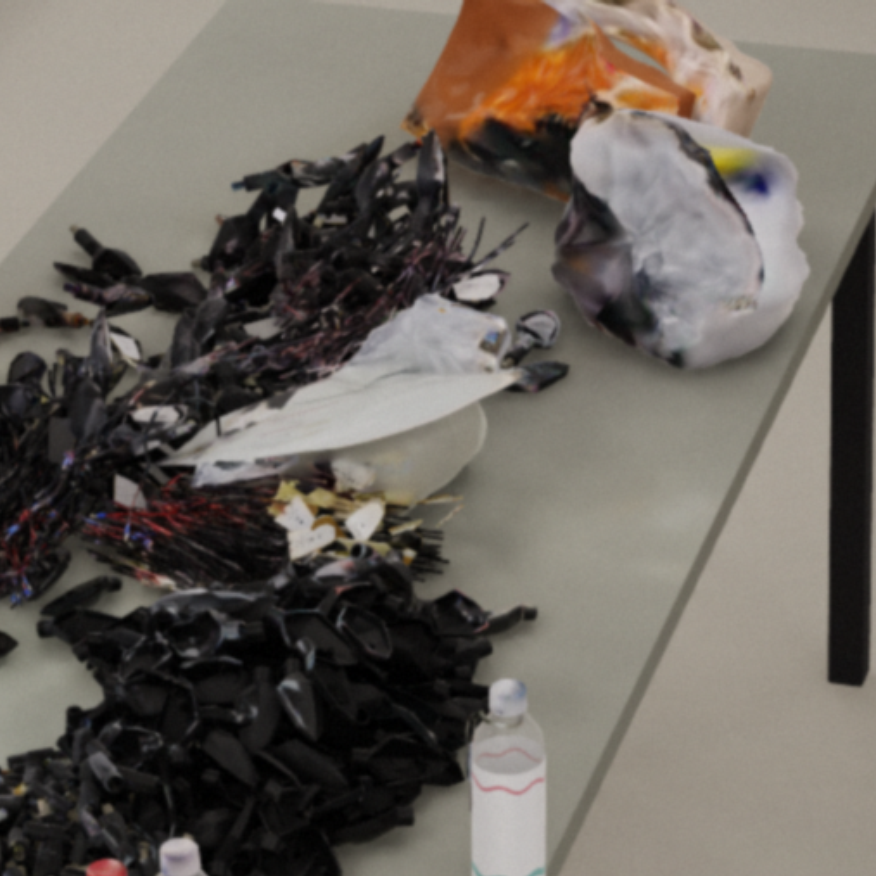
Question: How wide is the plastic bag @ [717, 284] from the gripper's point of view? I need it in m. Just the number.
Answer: 0.28

